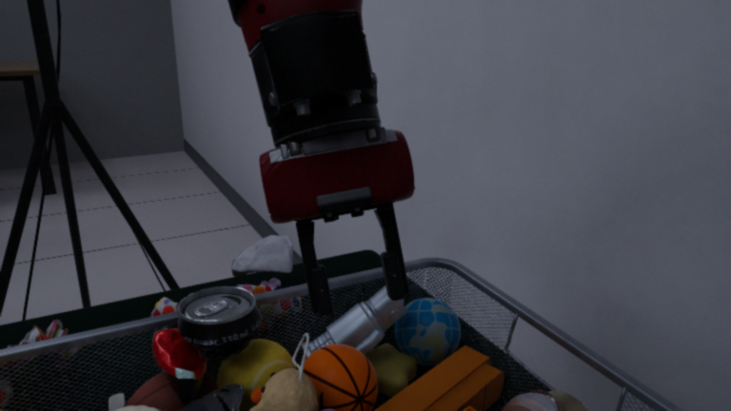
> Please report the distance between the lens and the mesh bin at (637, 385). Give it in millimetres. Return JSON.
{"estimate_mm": 333}
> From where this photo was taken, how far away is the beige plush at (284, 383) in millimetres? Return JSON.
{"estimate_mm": 337}
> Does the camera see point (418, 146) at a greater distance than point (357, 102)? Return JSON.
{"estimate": true}
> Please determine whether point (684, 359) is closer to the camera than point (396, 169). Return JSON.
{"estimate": false}
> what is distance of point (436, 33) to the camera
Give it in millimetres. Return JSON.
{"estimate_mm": 1157}
